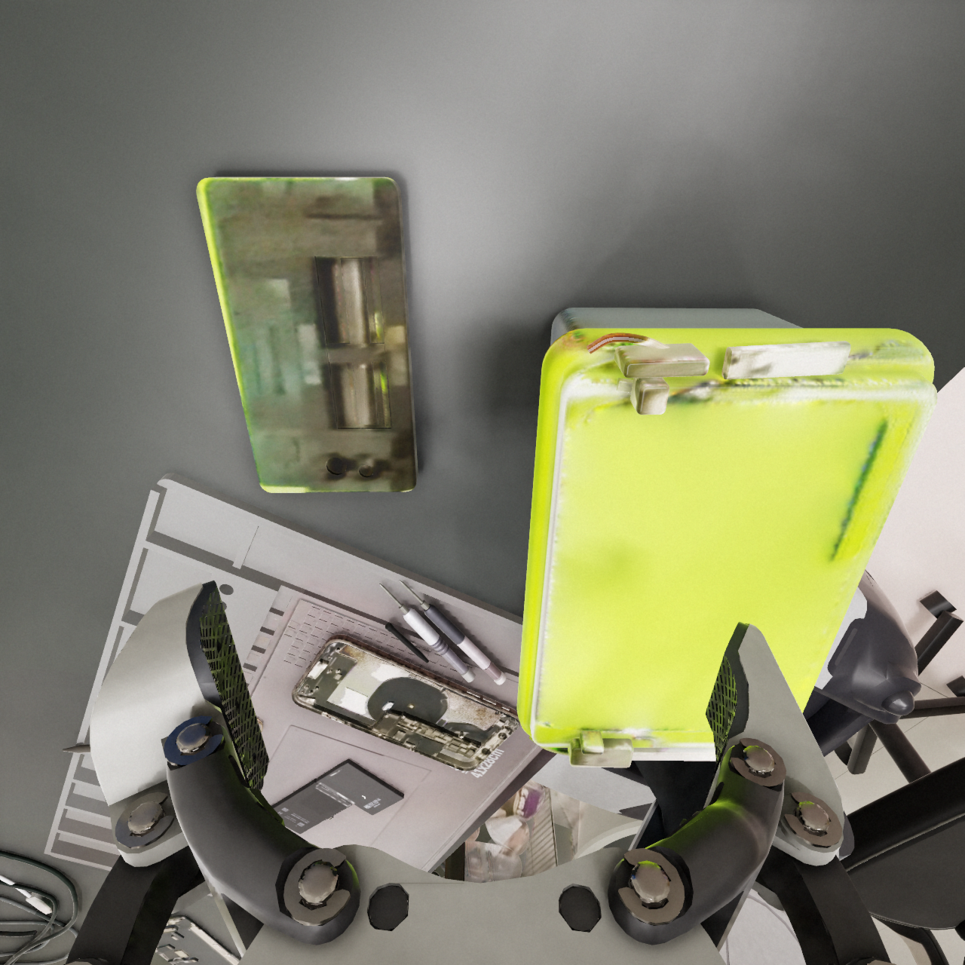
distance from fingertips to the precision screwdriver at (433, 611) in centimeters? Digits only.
17.9
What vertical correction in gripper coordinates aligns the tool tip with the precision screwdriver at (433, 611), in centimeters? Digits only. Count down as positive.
12.2
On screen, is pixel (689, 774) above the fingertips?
no
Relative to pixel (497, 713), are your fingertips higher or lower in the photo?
higher
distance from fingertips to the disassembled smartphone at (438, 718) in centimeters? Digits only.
26.2
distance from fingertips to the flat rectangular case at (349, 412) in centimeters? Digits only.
14.2
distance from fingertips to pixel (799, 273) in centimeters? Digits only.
20.6
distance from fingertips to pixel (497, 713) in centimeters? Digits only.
25.3
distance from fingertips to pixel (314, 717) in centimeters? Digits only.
28.8
